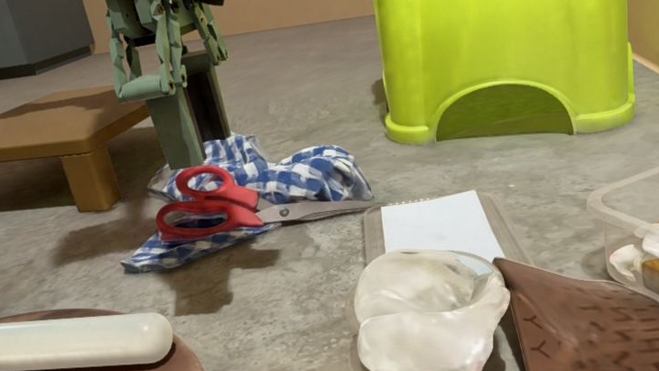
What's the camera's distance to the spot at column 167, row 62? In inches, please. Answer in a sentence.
In this image, the depth of the spot at column 167, row 62 is roughly 14.9 inches.
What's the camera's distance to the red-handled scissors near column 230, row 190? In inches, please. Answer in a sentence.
In this image, the depth of the red-handled scissors near column 230, row 190 is roughly 25.0 inches.
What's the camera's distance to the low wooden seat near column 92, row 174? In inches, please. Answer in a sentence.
In this image, the depth of the low wooden seat near column 92, row 174 is roughly 29.0 inches.
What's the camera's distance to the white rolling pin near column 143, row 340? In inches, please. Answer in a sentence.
In this image, the depth of the white rolling pin near column 143, row 340 is roughly 13.3 inches.
